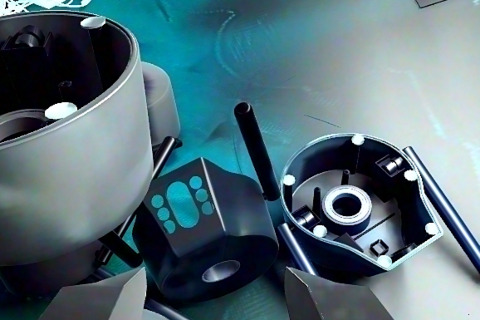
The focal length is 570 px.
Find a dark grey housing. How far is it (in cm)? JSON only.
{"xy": [394, 175], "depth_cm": 51.2}
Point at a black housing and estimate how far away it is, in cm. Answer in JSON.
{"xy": [233, 236], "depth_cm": 43.2}
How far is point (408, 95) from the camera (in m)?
0.630
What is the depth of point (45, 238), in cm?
22.8
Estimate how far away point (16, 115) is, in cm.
27.0
